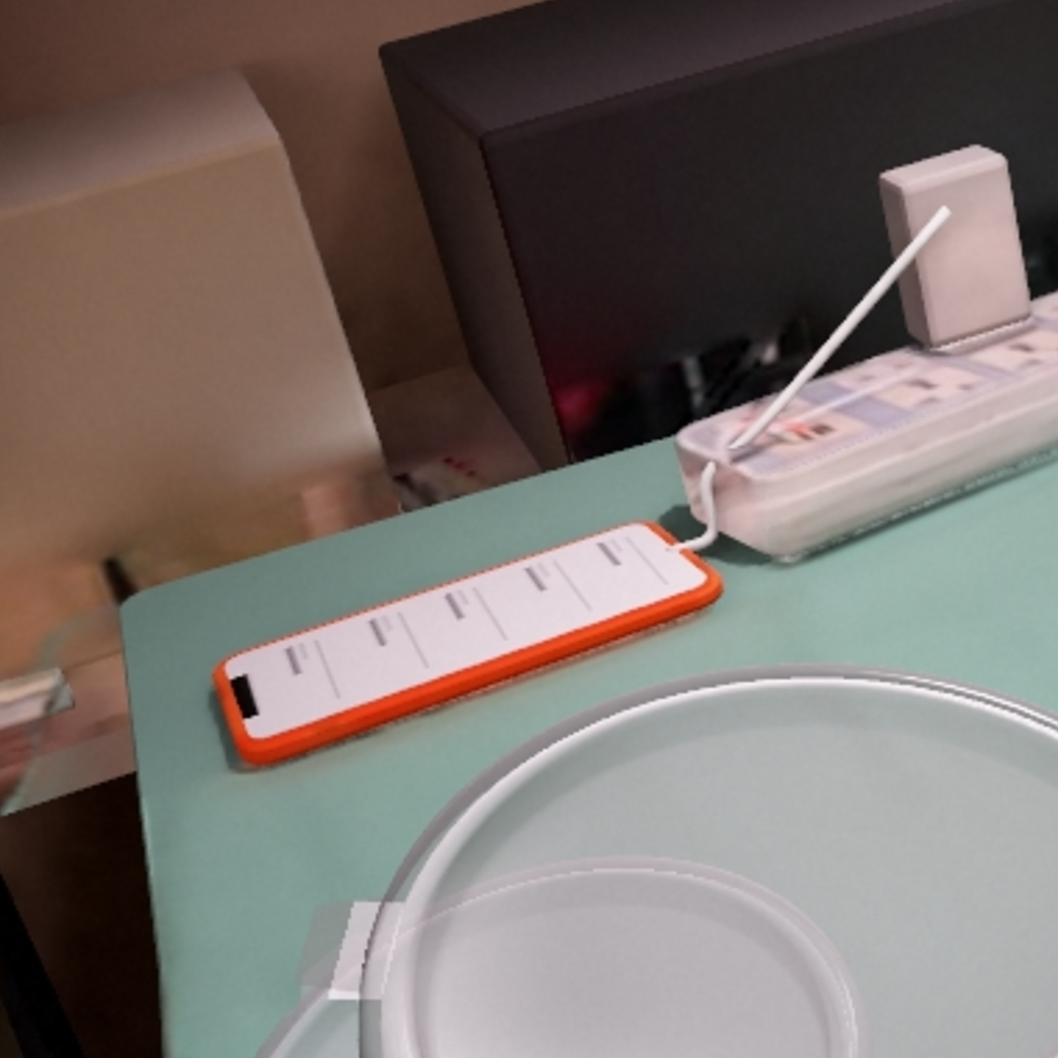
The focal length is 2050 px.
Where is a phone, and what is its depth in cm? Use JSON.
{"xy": [544, 602], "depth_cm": 64.5}
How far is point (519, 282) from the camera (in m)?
0.78
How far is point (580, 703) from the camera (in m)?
0.59
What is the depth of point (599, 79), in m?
0.80
